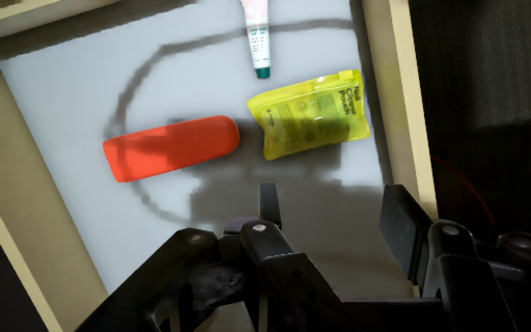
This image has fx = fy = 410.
Q1. left or right for the coral-red case seen at (x=138, y=157)
Answer in JSON.
A1. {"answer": "left"}

Q2. I need to know which of the spot at (x=24, y=17) and the yellow pouch is closer to the gripper fingertips. Answer in JSON.
A2. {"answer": "yellow pouch"}

Q3. What lateral and vertical jog brings the TCP onto the line toward the small white tube seen at (x=260, y=59)? In cm, please. No need to be exact. Answer in JSON. Count left and down as positive.
A3. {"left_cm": 3, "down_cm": -4}

Q4. L/R offset to the spot at (x=363, y=2) from the tips? In cm, please. No need to be exact. Answer in JSON. Use signs: + is left.
A4. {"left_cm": -5}

Q5. Is the coral-red case seen at (x=138, y=157) beyond where the jaws end up after a 37 cm advance along their pointing direction? Answer in JSON.
A5. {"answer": false}

Q6. Is the gripper going to be short of the small white tube seen at (x=260, y=59) even after moving 9 cm in the direction it points? Answer in JSON.
A6. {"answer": true}

Q7. fingertips—the spot at (x=118, y=170) distance? In cm, please. No need to be exact. Answer in JSON.
A7. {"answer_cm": 25}

Q8. Determine if the end effector, advanced 10 cm along its pointing direction, would still be short of the spot at (x=363, y=2). Answer in JSON.
A8. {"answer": true}

